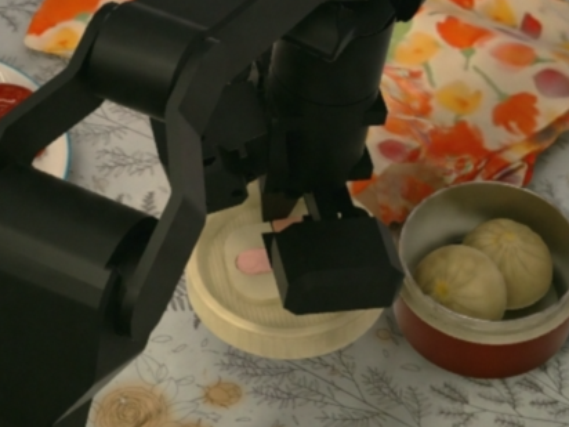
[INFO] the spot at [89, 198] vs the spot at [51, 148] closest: the spot at [89, 198]
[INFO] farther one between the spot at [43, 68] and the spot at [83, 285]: the spot at [43, 68]
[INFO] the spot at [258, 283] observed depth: 40.1 inches
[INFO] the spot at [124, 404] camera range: 42.3 inches
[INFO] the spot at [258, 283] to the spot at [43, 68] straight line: 12.5 inches
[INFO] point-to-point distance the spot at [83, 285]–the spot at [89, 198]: 1.5 inches
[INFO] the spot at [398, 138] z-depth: 44.8 inches
